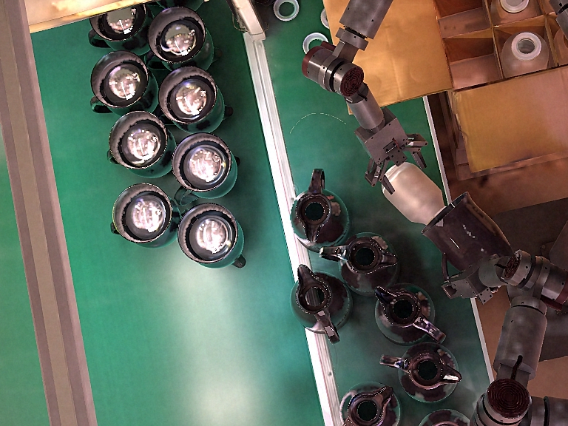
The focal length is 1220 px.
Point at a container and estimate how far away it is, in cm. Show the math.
Location: (129, 78)
Endpoints: (90, 83), (156, 83)
Span in pixels = 156 - 90 = 66 px
Physical span ≈ 14.9 cm
Depth = focal length · physical span / span in pixels = 1220 · 14.9 / 66 = 275.4 cm
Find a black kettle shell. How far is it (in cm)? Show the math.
Location: (464, 228)
Endpoints: (438, 248), (493, 221)
Span in pixels = √((493 - 438)² + (248 - 221)²) = 61 px
Physical span ≈ 12.6 cm
Depth = focal length · physical span / span in pixels = 1220 · 12.6 / 61 = 252.0 cm
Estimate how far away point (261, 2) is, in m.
2.811
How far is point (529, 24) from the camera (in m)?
2.504
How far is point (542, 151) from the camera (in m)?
2.573
